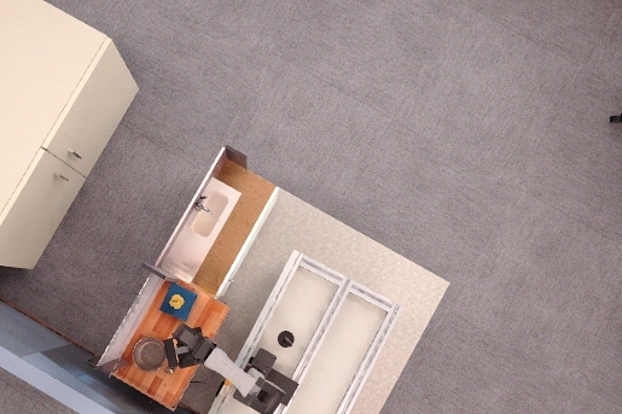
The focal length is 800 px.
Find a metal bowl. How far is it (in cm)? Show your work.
Location: (143, 355)
Edge pixels: (149, 337), (149, 371)
Size in pixels = 371 − 337 = 34 px
Real size ≈ 11.9 cm
Depth = focal length × real size / size in pixels = 800 × 11.9 / 34 = 280.0 cm
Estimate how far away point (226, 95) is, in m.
3.48
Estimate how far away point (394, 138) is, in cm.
344.6
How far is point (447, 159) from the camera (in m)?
3.43
